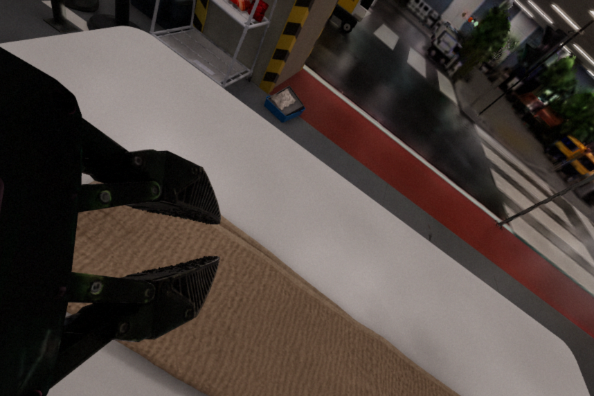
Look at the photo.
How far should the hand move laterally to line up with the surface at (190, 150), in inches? left: 5.0 inches
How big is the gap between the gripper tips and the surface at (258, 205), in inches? 8.2 inches
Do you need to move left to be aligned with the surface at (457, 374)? no
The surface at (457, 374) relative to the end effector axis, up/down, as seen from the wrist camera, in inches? down: 8.3 inches
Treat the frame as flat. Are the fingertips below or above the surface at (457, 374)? above
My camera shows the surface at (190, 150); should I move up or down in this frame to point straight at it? up
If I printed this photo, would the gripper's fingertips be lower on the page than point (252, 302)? no
